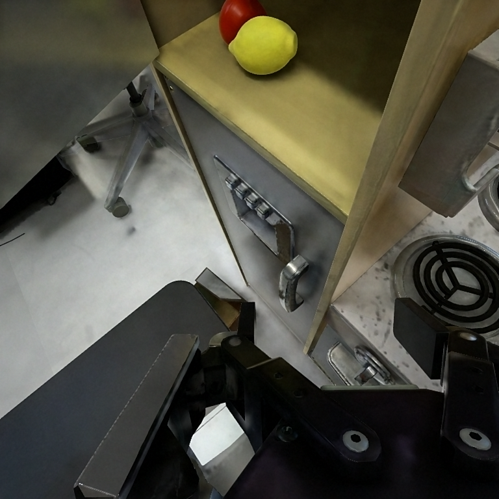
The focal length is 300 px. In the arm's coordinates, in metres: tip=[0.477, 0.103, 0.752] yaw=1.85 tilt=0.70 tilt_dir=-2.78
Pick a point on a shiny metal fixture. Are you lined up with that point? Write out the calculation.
Shiny metal fixture: pixel (369, 366)
Where the gripper would land if lowered vertically: (297, 376)
Error right in the image ≈ 0.073 m
Error up in the image ≈ -0.016 m (measured parallel to the ground, though from here the point appears above the landing spot)
Image right, in the arm's axes = (cos(yaw), sin(yaw)) = (cos(1.85), sin(1.85)) = (-0.276, 0.961)
Image up, in the arm's axes = (-sin(yaw), cos(yaw)) = (-0.961, -0.276)
Move = error right · image right + error up · image up = 0.073 · (-0.276, 0.961) + (-0.016) · (-0.961, -0.276) = (-0.005, 0.075) m
Target = tip + move = (0.477, 0.103) + (-0.005, 0.075) = (0.472, 0.178) m
Length of the move = √((-0.005)² + 0.075²) = 0.075 m
Lined up (within 0.02 m)? 0.075 ≥ 0.02, so no
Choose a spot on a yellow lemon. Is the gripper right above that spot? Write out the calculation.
Yellow lemon: pixel (254, 41)
Where the gripper would land if lowered vertically: (297, 376)
Error right in the image ≈ -0.030 m
Error up in the image ≈ 0.203 m
Image right, in the arm's axes = (cos(yaw), sin(yaw)) = (cos(1.85), sin(1.85)) = (-0.276, 0.961)
Image up, in the arm's axes = (-sin(yaw), cos(yaw)) = (-0.961, -0.276)
Move = error right · image right + error up · image up = -0.030 · (-0.276, 0.961) + 0.203 · (-0.961, -0.276) = (-0.187, -0.085) m
Target = tip + move = (0.477, 0.103) + (-0.187, -0.085) = (0.290, 0.018) m
Length of the move = √((-0.187)² + (-0.085)²) = 0.205 m
Lined up (within 0.02 m)? 0.205 ≥ 0.02, so no
